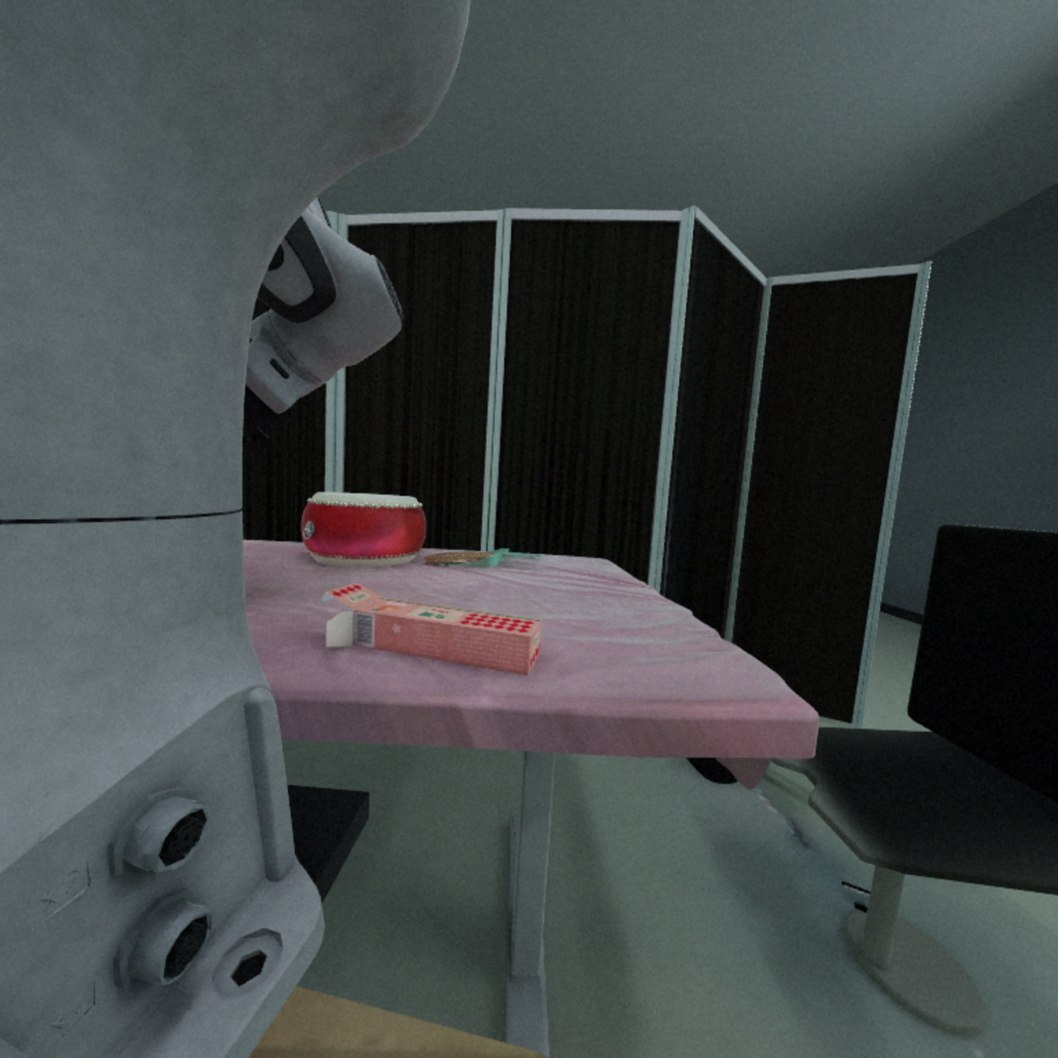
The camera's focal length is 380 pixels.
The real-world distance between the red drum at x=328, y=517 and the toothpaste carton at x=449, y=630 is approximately 461 millimeters.
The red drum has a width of 138 millimeters.
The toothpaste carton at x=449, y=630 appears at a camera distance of 350 millimeters.
